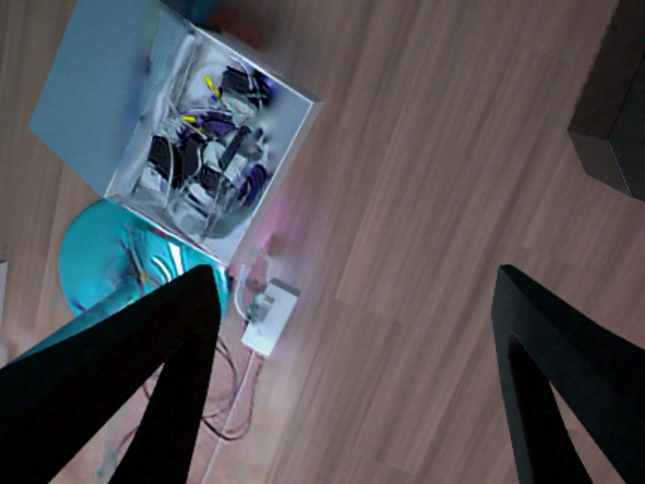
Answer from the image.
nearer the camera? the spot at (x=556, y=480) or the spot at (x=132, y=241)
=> the spot at (x=556, y=480)
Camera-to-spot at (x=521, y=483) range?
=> around 9.3 cm
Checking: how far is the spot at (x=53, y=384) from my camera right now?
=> around 6.5 cm
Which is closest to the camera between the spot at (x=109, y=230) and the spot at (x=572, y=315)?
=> the spot at (x=572, y=315)
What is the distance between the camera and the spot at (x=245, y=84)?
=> around 93.2 cm
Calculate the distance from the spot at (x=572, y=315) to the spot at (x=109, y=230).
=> around 111.4 cm
